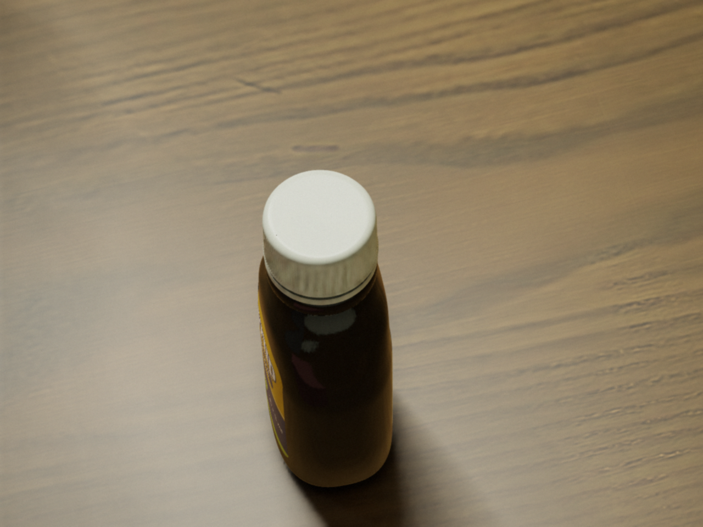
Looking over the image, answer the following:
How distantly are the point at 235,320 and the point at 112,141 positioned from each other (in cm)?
7.6

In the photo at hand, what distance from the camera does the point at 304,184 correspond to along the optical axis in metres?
0.601

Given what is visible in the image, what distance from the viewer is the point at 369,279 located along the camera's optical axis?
609 millimetres

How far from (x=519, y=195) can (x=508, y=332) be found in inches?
1.90

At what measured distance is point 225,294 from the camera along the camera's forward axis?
0.714 meters

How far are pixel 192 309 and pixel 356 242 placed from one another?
0.131 m

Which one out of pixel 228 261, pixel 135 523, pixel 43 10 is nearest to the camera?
pixel 135 523

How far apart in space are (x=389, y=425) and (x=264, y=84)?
14.2 centimetres

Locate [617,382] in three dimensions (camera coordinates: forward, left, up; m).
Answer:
(0.698, -0.078, -0.035)

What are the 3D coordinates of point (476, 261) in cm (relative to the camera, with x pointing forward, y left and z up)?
(71.9, -3.8, 0.1)

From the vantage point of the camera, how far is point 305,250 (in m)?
0.591

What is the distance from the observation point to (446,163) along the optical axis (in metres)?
0.737

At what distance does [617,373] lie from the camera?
2.294 ft

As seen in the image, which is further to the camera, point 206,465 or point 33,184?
point 33,184

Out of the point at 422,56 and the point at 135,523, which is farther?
the point at 422,56

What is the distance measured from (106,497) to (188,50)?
0.158 meters

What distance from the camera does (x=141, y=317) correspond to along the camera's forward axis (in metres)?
0.711

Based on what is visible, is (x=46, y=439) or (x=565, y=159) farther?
(x=565, y=159)

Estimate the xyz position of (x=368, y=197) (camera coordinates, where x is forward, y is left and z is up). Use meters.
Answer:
(0.599, -0.004, 0.017)

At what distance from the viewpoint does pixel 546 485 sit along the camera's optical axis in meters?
0.681

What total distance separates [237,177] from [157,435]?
0.091m

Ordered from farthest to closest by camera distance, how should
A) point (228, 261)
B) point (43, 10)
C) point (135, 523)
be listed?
point (43, 10) > point (228, 261) > point (135, 523)

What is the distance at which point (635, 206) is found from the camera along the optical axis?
2.390 ft
